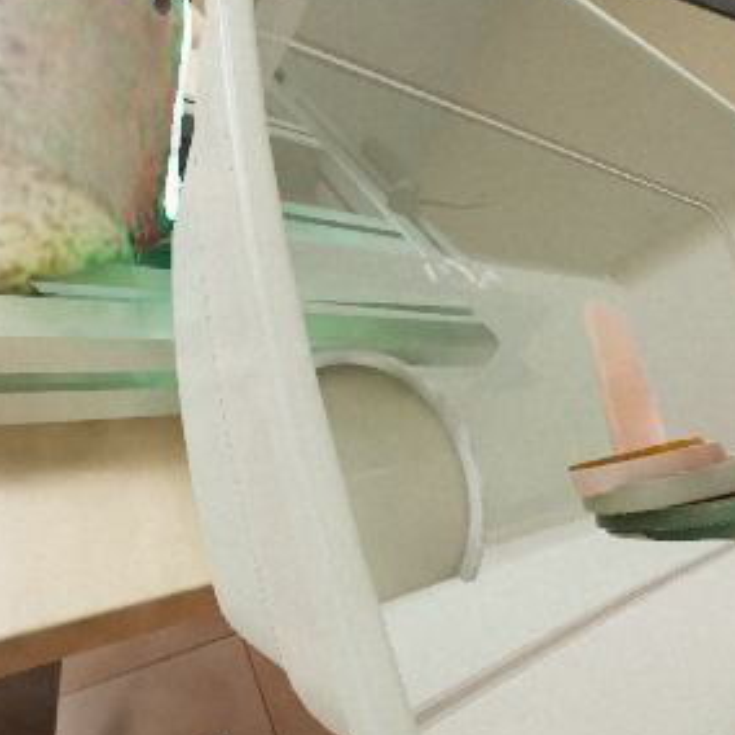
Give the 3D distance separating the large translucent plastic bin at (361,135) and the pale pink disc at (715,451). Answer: Around 19.7 centimeters
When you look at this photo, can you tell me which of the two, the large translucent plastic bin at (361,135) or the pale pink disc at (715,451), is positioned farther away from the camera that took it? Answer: The pale pink disc
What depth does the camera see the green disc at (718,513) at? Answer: Around 19.7 centimeters
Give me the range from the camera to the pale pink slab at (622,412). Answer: Around 29.8 centimeters
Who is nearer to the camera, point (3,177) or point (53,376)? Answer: Point (3,177)
